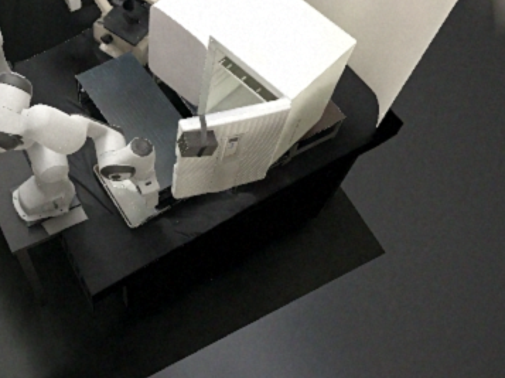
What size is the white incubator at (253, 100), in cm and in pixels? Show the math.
Real span ≈ 69.8 cm
Opposite edges: (210, 192), (301, 0)
Span in the image = √((301 − 210)² + (192 − 0)²) = 212 px
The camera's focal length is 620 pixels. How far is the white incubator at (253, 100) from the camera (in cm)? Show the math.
Distance = focal length × real span / span in the image = 620 × 69.8 / 212 = 204.1 cm
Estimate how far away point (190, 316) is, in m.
2.92
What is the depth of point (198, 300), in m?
2.95
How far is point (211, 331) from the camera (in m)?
2.90
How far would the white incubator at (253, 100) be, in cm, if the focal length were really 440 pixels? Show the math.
Distance = focal length × real span / span in the image = 440 × 69.8 / 212 = 144.9 cm
